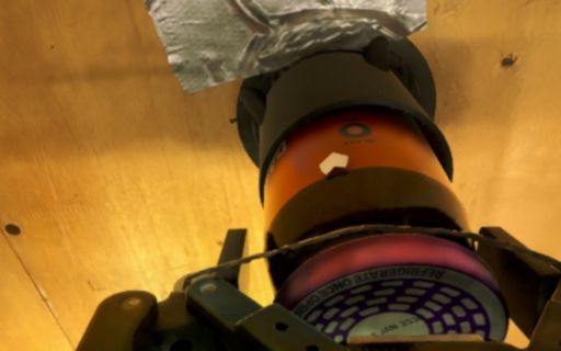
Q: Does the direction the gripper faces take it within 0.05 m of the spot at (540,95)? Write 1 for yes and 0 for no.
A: 0
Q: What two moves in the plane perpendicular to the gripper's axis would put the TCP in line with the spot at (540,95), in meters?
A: right: 0.108 m; up: 0.049 m
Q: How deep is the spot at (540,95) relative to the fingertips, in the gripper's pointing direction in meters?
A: ~0.069 m
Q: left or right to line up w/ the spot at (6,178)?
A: left
